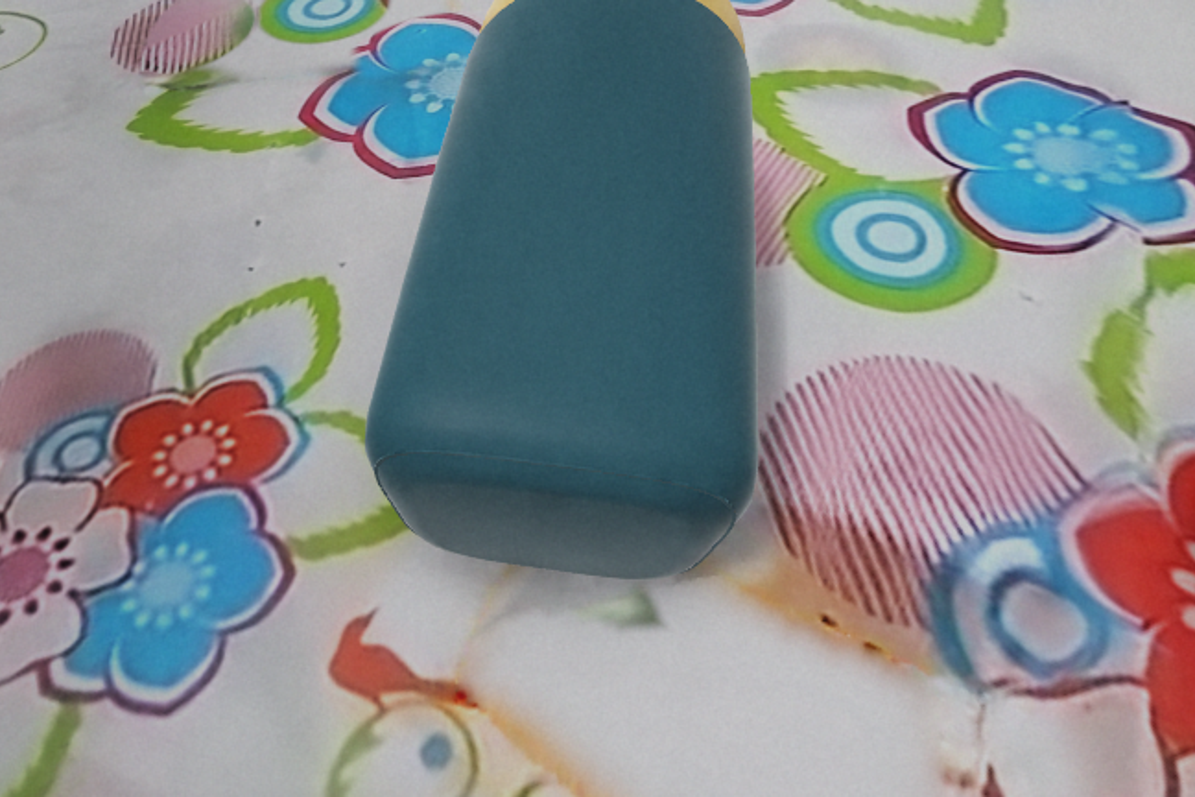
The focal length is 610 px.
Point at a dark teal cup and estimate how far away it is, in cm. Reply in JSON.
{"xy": [504, 393], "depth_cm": 7.5}
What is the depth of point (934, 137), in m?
0.18
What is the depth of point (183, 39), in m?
0.23
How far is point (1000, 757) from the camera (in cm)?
10.2
